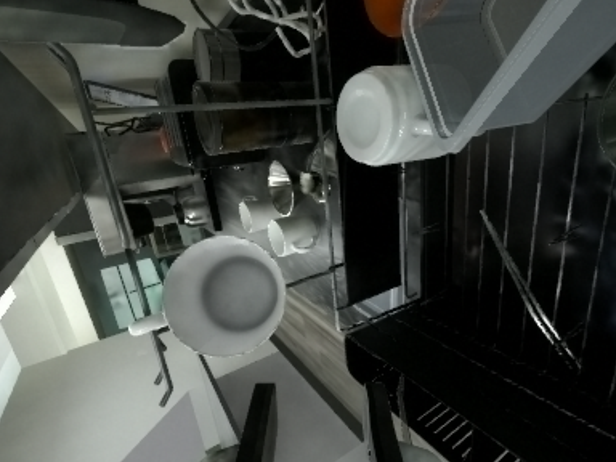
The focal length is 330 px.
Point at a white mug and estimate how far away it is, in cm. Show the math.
Pixel: (294, 226)
Edge pixels: (269, 238), (320, 230)
Apparent size = sqrt((320 - 269)^2 + (238 - 230)^2) = 52 px
True size ≈ 11.5 cm
Depth = focal length * true size / apparent size = 330 * 11.5 / 52 = 73.0 cm
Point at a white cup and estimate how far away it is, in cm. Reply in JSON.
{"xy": [218, 286], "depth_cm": 26.6}
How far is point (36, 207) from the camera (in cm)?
54.2
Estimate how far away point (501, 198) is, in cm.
33.8
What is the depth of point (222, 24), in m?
0.599
